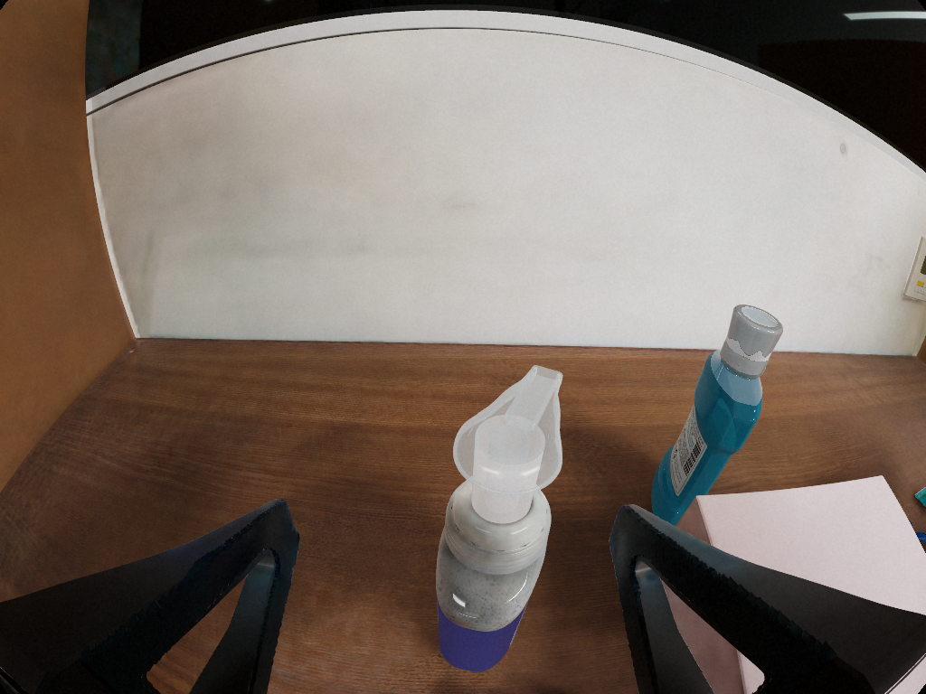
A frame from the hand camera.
Query: what sideways move puts the gripper in line with the pump soap bottle @ x=487, y=635? I need it in mm.
Result: right by 12 millimeters
Query: Which way to the teal mouthwash bottle @ x=684, y=472 from the tool tip, left or right?
Result: right
Query: Which direction, left or right, aligns the end effector with the point at x=304, y=516?
Result: left
Query: Move the end effector until it points at the point at x=477, y=547 — how far in each direction, sideways and vertical? I need it in mm.
Result: right by 8 millimeters and down by 38 millimeters
Query: Along the approach direction, how far is the teal mouthwash bottle @ x=684, y=472 past the fingertips? I need it in mm.
Result: 121 millimeters
Query: Am I supposed to move up or down in my camera frame to point at the pump soap bottle @ x=487, y=635?
Result: down
